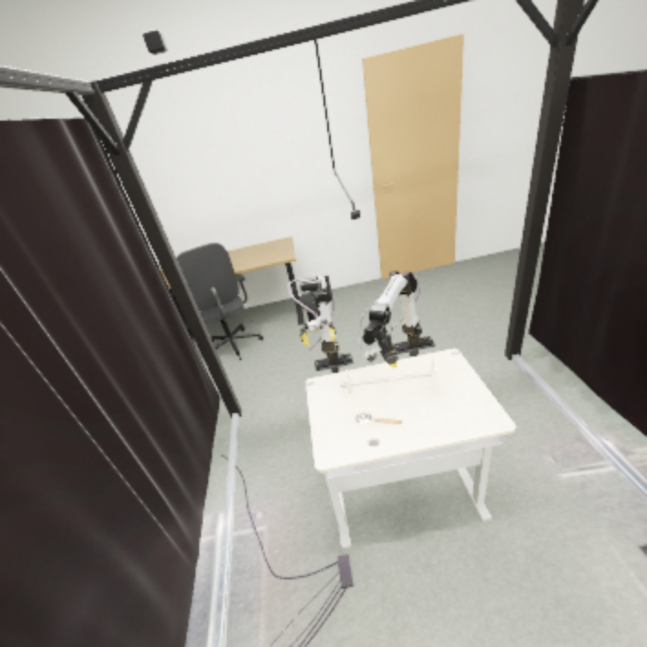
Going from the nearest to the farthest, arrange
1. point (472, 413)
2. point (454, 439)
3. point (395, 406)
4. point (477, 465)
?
point (454, 439)
point (472, 413)
point (395, 406)
point (477, 465)

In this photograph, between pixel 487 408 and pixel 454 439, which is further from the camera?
pixel 487 408

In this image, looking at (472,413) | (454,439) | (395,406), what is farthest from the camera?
(395,406)

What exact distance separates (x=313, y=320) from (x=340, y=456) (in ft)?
1.85

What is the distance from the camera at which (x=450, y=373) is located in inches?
67.72

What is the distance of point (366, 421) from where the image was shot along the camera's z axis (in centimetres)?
152.3

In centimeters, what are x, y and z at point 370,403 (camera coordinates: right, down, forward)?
(22.0, 37.8, 164.1)

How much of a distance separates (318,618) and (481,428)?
1141 mm

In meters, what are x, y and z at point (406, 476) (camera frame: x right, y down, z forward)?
(0.406, 0.741, 1.655)

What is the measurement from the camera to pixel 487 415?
144.9cm

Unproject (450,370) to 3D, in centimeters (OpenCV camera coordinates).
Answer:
(61.5, 23.9, 174.4)

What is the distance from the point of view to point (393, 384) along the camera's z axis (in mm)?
1724

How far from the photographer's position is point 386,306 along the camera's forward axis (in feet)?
5.17

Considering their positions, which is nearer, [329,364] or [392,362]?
[392,362]

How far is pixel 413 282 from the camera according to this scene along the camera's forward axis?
5.645 ft

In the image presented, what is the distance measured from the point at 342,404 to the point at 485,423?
1.995 ft

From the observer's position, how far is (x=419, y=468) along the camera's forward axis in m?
1.64

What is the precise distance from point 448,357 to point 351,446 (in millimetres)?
731

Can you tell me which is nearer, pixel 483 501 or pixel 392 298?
pixel 392 298

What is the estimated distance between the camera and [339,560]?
1.68m

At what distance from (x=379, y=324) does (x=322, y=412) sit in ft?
1.55

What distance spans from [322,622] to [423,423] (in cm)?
102.9

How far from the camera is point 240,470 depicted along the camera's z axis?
92.12 inches
